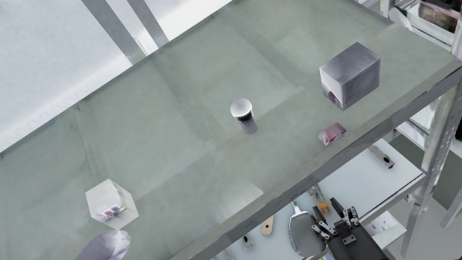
the grey carton aperture needed = 10.7 centimeters
the grey carton at (x=360, y=61) / the pinkish packet at (x=325, y=137) distance = 12.7 centimeters
